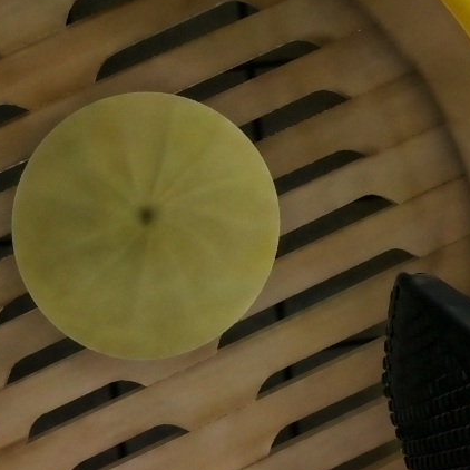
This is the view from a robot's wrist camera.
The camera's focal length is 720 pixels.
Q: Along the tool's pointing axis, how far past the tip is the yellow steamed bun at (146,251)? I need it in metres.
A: Around 0.015 m.
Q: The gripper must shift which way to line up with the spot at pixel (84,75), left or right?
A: Left.
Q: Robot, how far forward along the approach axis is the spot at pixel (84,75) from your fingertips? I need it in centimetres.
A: Around 6.6 cm.
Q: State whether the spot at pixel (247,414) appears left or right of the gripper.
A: Right.
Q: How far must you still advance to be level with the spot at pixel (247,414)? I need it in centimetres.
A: Around 3.6 cm.
